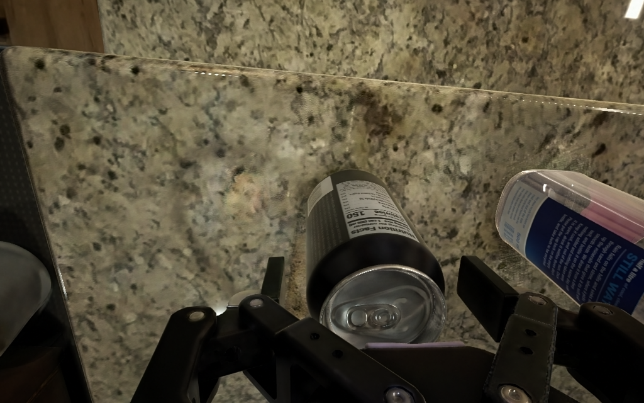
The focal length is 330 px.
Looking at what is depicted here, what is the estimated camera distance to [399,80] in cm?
32.9

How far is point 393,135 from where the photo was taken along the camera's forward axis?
233mm

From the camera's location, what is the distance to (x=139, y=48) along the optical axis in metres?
0.308

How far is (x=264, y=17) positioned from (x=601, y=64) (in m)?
0.340

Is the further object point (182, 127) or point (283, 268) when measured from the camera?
point (182, 127)

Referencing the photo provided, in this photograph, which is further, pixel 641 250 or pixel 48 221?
pixel 48 221

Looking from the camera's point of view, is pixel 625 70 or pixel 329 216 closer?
pixel 329 216

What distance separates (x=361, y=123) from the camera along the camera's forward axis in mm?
229

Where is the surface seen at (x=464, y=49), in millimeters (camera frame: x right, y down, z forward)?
(140, -149, 321)

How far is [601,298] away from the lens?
0.163 meters

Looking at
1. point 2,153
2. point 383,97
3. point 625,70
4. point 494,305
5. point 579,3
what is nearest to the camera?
point 494,305

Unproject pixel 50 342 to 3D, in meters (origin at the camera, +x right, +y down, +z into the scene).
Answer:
(-1.212, 0.628, 1.463)

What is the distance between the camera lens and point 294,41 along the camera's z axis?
1.022 ft

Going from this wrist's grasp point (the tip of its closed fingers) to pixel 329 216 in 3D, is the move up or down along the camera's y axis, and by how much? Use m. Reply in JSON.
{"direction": "up", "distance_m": 0.024}

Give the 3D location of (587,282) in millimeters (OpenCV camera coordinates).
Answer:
(139, 42, 171)

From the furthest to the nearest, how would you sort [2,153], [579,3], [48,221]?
[2,153]
[579,3]
[48,221]

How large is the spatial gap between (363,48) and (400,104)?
0.404 ft

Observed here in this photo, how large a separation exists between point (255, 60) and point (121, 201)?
176 millimetres

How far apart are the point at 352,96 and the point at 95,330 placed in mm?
294

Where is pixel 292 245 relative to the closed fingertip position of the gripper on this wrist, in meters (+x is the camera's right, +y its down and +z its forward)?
(-0.048, 0.004, 0.092)

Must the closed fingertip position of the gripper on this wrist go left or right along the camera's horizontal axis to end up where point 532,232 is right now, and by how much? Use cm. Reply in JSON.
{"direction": "right", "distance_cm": 11.3}

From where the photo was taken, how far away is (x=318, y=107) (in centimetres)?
22.3

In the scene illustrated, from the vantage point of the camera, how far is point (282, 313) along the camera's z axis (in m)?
0.105

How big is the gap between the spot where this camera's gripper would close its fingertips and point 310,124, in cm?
10.7

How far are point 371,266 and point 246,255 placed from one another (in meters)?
0.156

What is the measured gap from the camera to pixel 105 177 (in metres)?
0.235

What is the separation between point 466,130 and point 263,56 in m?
0.200
